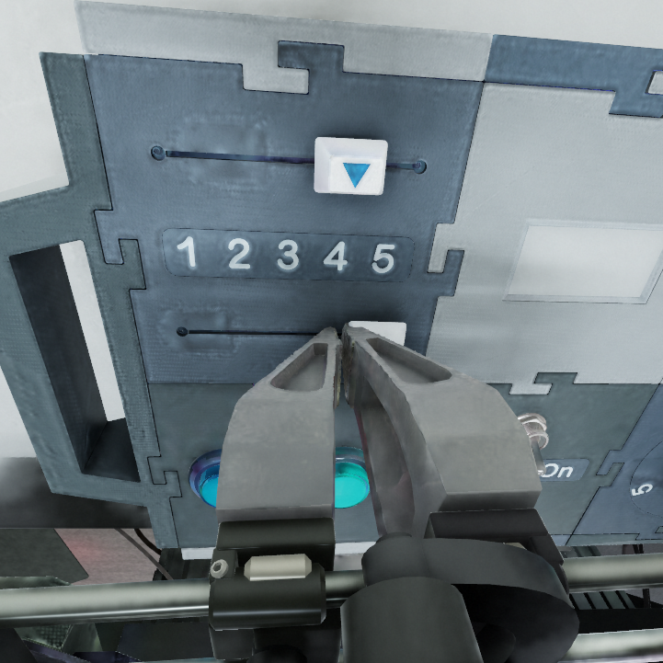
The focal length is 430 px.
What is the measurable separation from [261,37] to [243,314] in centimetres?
7.7

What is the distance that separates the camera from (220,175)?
11.8cm

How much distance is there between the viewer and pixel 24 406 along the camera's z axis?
0.155 m

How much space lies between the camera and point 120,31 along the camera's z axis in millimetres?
100

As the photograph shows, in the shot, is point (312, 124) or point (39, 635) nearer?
point (312, 124)

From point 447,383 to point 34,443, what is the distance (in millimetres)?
159

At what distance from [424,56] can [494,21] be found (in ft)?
0.332

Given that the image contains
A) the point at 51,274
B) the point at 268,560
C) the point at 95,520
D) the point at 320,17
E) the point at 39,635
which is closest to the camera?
the point at 268,560

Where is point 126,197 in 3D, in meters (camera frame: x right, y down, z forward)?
(-0.057, -0.038, 0.119)

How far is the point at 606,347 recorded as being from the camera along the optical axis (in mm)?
162

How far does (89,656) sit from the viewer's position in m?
0.219

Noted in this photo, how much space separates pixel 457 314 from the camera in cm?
14.9

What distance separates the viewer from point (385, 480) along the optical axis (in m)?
0.116

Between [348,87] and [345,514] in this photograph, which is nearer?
[348,87]

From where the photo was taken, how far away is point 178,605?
62 mm

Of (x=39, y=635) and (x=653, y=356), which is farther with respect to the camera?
(x=39, y=635)

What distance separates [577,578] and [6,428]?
12.35 inches

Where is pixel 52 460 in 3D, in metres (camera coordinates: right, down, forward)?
(-0.110, 0.051, 0.169)

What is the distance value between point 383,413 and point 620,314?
9.7cm

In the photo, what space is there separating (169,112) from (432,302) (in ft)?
0.315

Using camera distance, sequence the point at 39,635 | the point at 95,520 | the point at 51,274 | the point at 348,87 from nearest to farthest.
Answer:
the point at 348,87, the point at 51,274, the point at 39,635, the point at 95,520

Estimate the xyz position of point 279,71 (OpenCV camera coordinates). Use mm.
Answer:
(-13, -65, 106)

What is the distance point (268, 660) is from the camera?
65 millimetres
